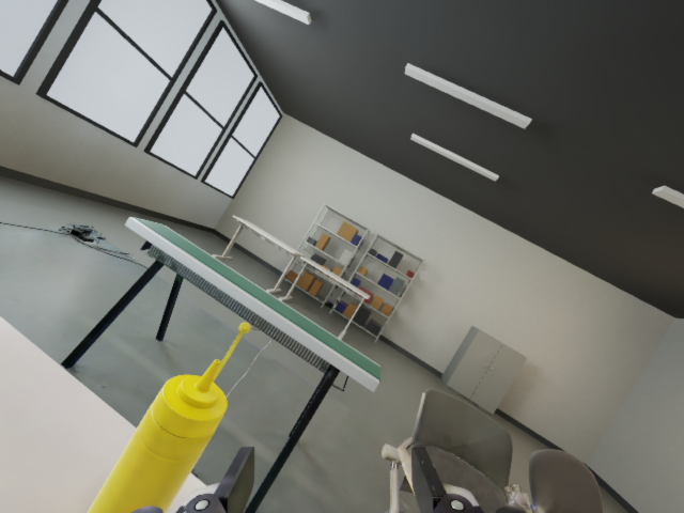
The distance between the lens and pixel (434, 486) is 13 centimetres.
In the real scene, the yellow squeeze bottle at (134, 483) and pixel (434, 486) are separated by 26 centimetres, point to point.
Of the yellow squeeze bottle at (134, 483) and pixel (157, 362), the one in front from the camera's view is the yellow squeeze bottle at (134, 483).
In camera coordinates, pixel (557, 473) has a depth of 103 centimetres.
Looking through the camera, pixel (316, 477) is about 155 centimetres away.
Pixel (447, 420) has a depth from the camera of 105 centimetres.
